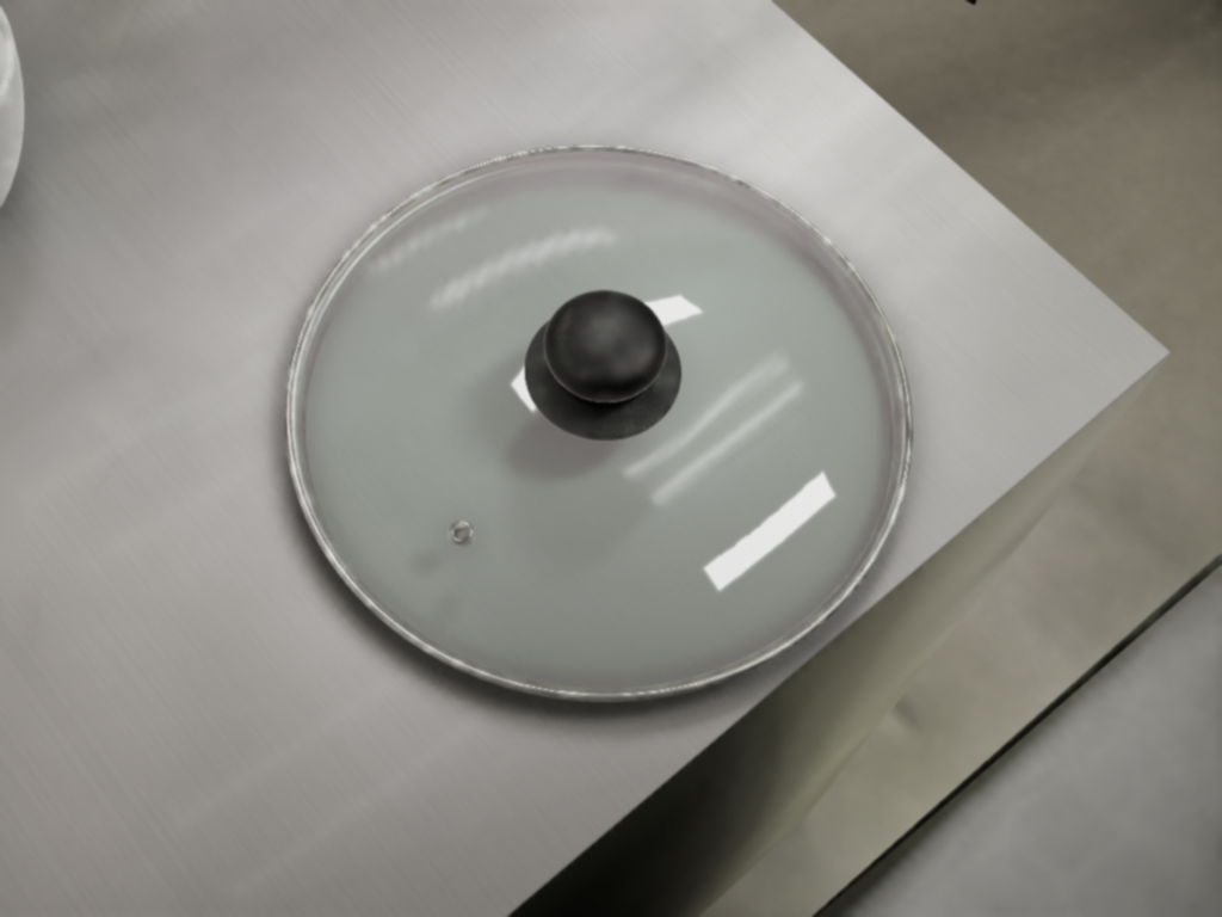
Question: Let me know whether the lid exceeds 200 millimeters in width.
Answer: Yes

Question: Tell me how far into the scene the lid sits, measured from the camera. Use a full sentence.
Answer: The camera sees the lid at a depth of 523 millimeters.

